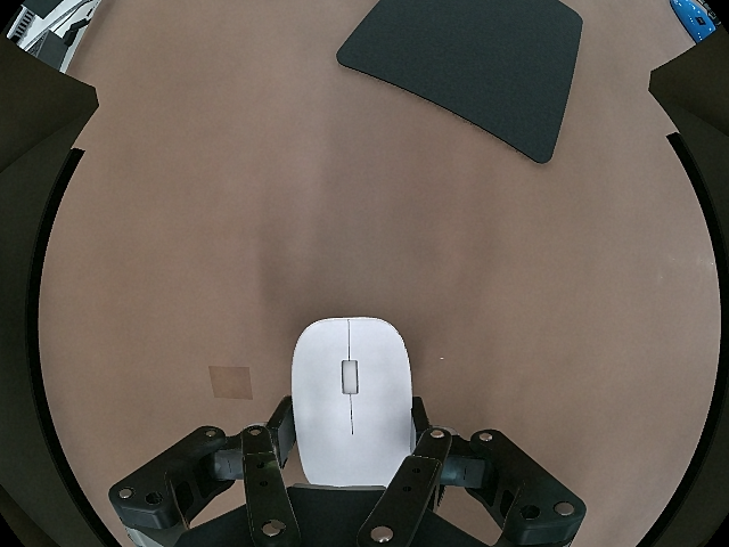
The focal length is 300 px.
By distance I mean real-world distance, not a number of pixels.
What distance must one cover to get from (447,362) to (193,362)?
16.9 cm

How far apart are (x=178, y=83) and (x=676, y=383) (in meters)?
0.534

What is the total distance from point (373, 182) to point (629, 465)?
36.4 cm

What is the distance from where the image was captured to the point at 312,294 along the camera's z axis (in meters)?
0.175

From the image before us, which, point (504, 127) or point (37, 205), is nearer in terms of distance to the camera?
point (37, 205)

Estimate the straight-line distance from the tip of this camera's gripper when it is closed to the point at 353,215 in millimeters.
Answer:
112

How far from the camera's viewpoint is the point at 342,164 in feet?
0.566

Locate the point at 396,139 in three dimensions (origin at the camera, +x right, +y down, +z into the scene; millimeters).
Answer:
(20, -82, 172)

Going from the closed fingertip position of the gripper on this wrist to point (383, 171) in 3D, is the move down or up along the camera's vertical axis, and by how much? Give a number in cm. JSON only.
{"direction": "up", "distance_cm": 13.7}

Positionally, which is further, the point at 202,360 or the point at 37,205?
the point at 202,360

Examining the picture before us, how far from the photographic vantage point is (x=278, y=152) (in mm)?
173

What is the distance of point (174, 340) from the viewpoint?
0.581ft

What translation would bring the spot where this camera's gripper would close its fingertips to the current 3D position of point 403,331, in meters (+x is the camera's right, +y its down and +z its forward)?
(0.028, -0.042, 0.022)

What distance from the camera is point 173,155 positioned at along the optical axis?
17.4 cm

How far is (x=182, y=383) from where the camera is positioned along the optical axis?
0.584 ft

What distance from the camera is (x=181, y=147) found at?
17.4 cm

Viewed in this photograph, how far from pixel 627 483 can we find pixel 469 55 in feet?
1.426

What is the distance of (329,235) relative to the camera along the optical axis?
174 millimetres

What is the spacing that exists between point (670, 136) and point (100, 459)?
395mm

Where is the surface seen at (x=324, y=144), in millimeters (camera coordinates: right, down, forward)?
(-25, -80, 172)

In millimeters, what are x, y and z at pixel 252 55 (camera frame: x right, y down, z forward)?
(-83, -162, 171)

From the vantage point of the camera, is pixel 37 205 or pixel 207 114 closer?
pixel 37 205

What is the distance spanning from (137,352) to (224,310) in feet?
0.304

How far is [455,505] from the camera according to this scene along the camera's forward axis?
0.178m

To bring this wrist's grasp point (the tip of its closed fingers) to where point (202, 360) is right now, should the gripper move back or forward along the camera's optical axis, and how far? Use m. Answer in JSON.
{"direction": "forward", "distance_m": 0.025}
